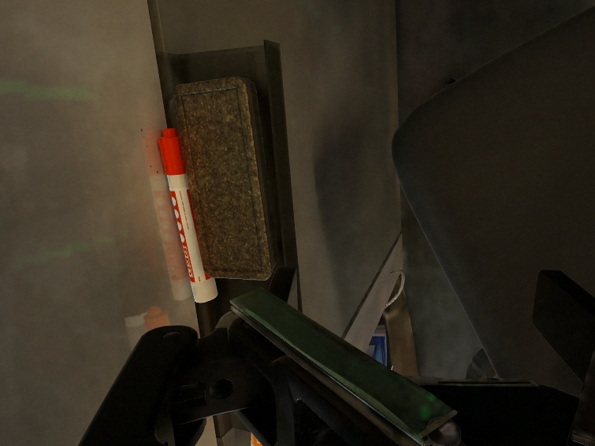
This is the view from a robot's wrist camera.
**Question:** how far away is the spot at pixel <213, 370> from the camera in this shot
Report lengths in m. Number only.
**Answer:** 0.107

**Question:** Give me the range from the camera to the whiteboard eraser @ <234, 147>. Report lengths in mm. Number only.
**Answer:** 263

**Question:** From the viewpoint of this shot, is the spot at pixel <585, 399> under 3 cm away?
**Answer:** Nope

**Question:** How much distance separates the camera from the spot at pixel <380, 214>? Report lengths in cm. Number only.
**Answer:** 92.2

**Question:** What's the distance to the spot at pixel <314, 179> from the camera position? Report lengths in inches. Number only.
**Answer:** 21.5

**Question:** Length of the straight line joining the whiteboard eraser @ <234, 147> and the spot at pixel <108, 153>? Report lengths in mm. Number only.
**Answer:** 69

